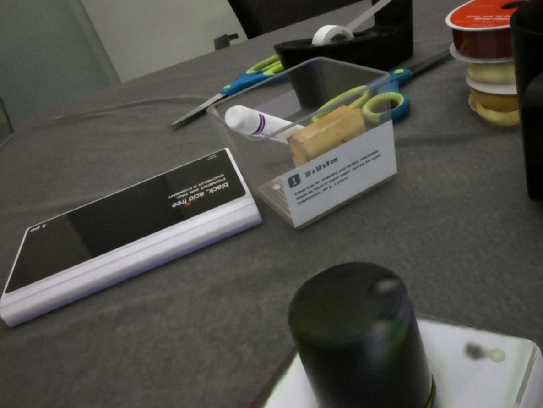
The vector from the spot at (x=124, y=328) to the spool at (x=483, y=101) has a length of 308 millimeters.
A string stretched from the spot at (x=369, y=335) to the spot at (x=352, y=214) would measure 217 millimeters.
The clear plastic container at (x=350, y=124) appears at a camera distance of 316 millimeters.
